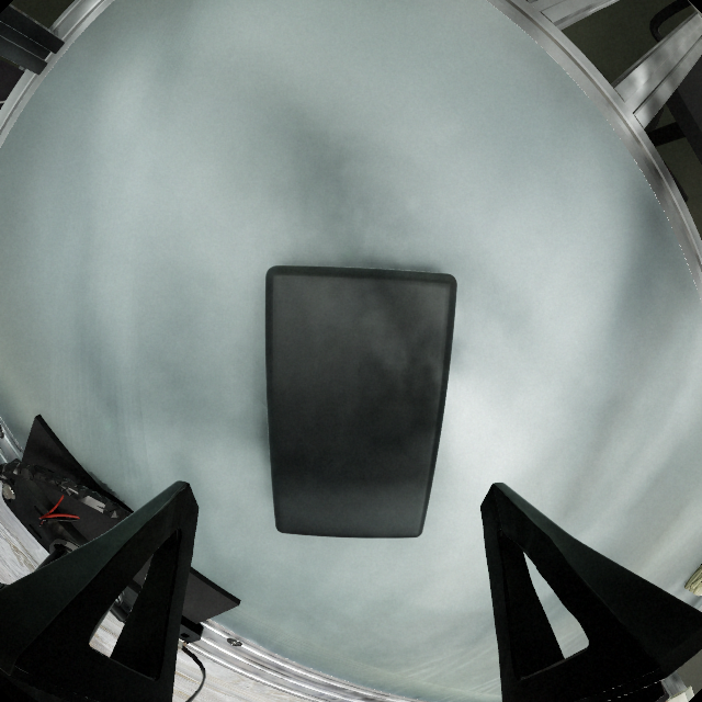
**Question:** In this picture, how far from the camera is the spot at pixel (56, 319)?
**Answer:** 13.3 cm

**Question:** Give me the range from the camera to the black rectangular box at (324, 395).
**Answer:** 12.0 cm

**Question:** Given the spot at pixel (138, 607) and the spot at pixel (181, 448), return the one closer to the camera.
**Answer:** the spot at pixel (138, 607)

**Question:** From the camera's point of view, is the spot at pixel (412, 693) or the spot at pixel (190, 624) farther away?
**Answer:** the spot at pixel (412, 693)

